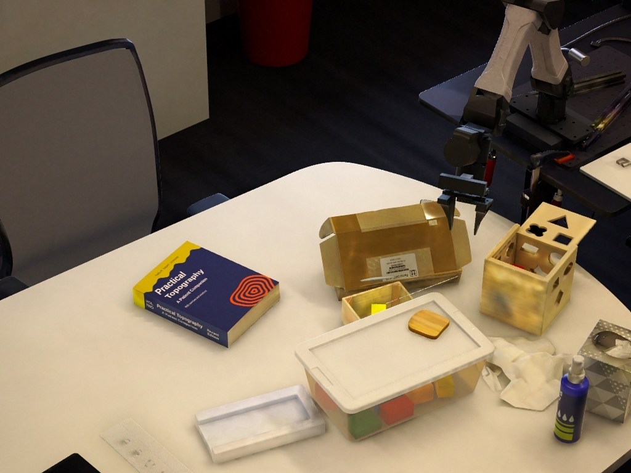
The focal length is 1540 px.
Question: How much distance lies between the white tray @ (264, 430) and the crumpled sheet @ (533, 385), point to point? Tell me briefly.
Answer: It comes to 0.53 m.

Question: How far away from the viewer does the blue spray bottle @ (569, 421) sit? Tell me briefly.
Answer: 2.83 m.

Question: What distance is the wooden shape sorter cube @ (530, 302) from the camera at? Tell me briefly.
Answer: Roughly 3.07 m.

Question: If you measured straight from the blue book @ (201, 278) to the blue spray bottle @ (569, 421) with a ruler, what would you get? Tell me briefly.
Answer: Around 0.82 m, point to point.

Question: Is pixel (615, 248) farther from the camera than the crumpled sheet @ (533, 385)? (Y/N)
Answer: Y

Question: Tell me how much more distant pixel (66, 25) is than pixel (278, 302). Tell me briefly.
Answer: Roughly 1.33 m.

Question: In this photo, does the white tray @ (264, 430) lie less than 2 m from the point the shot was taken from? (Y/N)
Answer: N

